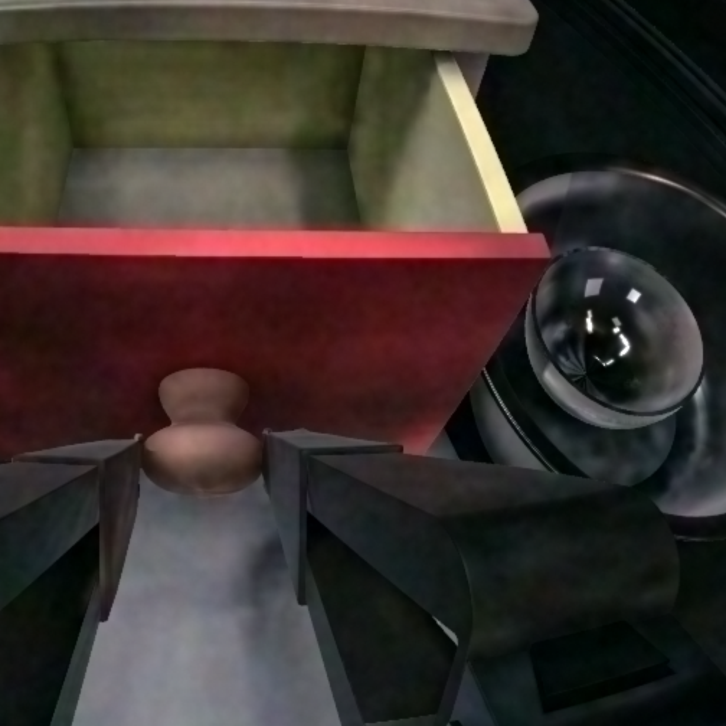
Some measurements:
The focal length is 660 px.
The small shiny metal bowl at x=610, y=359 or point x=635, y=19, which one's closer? The small shiny metal bowl at x=610, y=359.
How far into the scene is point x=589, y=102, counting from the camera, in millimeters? 303 millimeters.
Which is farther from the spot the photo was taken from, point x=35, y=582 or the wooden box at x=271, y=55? The wooden box at x=271, y=55.
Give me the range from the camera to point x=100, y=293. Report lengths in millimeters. 99 millimeters.
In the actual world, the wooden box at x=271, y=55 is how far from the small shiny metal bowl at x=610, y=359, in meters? 0.151 meters.
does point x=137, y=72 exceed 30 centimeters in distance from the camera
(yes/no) No.
